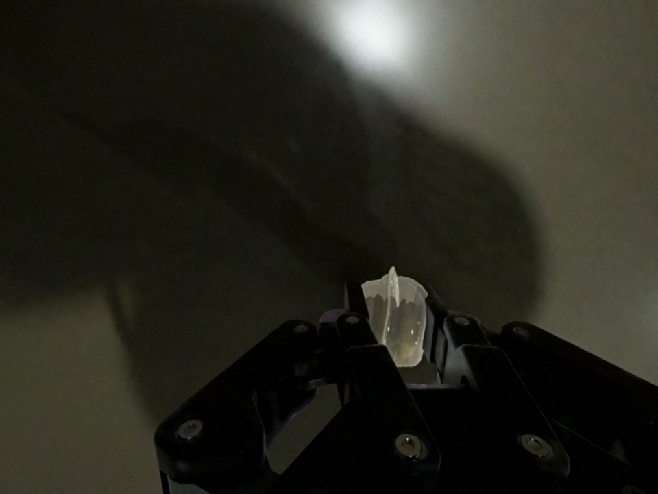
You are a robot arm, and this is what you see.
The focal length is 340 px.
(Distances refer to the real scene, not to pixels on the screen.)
(1) How far is the spot at pixel (148, 431) located from the spot at pixel (623, 397)? Use a full sentence.
Solution: Measured point to point, the spot at pixel (148, 431) and the spot at pixel (623, 397) are 9.2 in apart.
(2) How far is the spot at pixel (148, 431) from me, looking through this camera? Use a full sentence.
Solution: The spot at pixel (148, 431) appears at a camera distance of 8.2 in.
(3) Report the depth value at the spot at pixel (132, 85). Use a full sentence.
Solution: Along the camera's viewing axis, the spot at pixel (132, 85) is 6.1 in out.
(4) If I'm looking through this camera, how far away is the spot at pixel (506, 189)? Use a full sentence.
Solution: The camera sees the spot at pixel (506, 189) at a depth of 6.6 in.
(5) How far is the spot at pixel (623, 397) from where the picture was taken? Use a full sentence.
Solution: The distance from the camera to the spot at pixel (623, 397) is 3.5 in.
(6) I want the one farther from the camera, the spot at pixel (371, 186) or the spot at pixel (500, 438). Use a full sentence.
Solution: In terms of distance to the camera, between the spot at pixel (371, 186) and the spot at pixel (500, 438) the larger belongs to the spot at pixel (371, 186).
(7) what is distance between the spot at pixel (132, 85) and the spot at pixel (179, 122)
Use a full sentence.
Solution: The spot at pixel (132, 85) and the spot at pixel (179, 122) are 1.0 in apart.
(8) In three-dimensional space, how far apart are the spot at pixel (500, 438) and the spot at pixel (506, 189)? Use a full sentence.
Solution: Measured point to point, the spot at pixel (500, 438) and the spot at pixel (506, 189) are 5.1 in apart.
